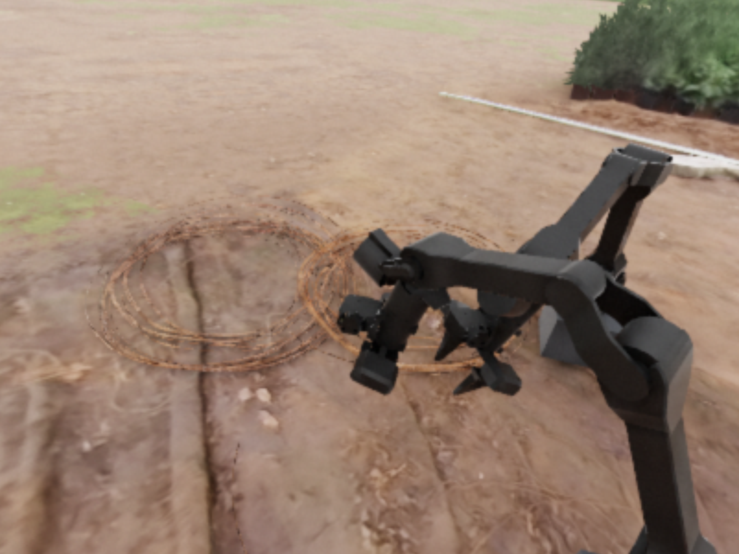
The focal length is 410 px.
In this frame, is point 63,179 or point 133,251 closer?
point 133,251

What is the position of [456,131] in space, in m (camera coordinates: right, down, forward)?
(0.467, -0.777, 2.225)

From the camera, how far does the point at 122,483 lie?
2.229ft

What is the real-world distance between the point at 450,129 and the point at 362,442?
6.272 ft

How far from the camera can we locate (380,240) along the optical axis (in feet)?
1.882

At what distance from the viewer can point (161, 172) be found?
164.1cm

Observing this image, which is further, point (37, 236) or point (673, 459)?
point (37, 236)

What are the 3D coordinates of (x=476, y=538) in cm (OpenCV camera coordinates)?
(16.9, 41.5, 63.4)

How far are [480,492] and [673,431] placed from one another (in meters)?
0.433

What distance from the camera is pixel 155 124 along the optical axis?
2078mm

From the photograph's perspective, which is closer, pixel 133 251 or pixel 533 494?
pixel 533 494

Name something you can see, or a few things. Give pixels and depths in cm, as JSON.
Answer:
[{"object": "flat stone", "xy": [686, 166], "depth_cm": 184.8}]

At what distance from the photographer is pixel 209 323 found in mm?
983

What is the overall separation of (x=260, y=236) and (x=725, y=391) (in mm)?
1280

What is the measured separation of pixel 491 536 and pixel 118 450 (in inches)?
25.72

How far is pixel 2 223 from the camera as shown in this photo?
4.149ft

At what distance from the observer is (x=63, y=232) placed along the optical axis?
1.236 m

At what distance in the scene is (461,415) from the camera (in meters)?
0.842
